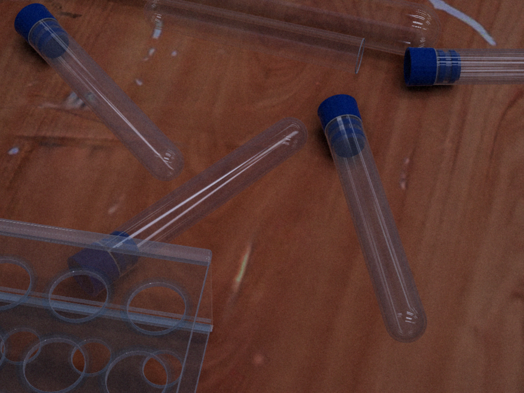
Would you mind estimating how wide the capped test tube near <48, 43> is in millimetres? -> Approx. 12 millimetres
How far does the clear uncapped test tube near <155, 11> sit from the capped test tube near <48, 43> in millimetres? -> Approx. 38 millimetres
